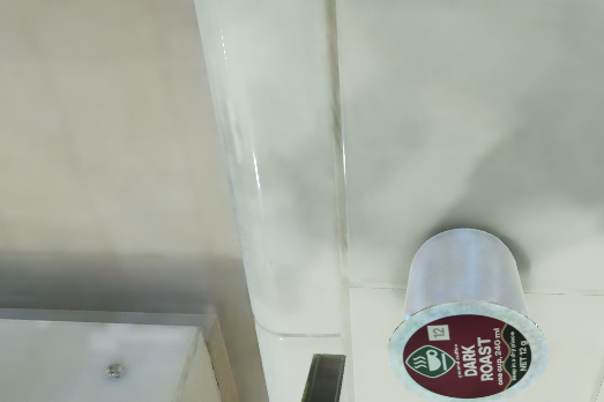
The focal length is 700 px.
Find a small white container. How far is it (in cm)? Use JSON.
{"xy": [455, 292], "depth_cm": 21.4}
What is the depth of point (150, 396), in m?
1.397
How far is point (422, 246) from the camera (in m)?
0.246
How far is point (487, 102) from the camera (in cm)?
21.1
